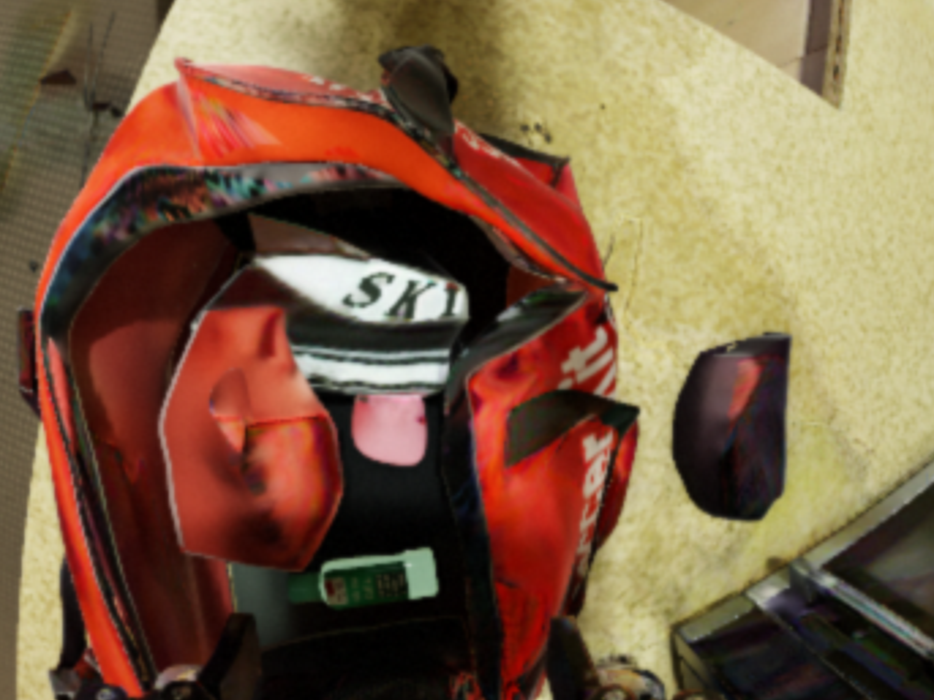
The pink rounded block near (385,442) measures 4.4 cm across.
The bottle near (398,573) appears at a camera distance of 42.9 cm.
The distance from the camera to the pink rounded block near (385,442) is 34.6 cm.
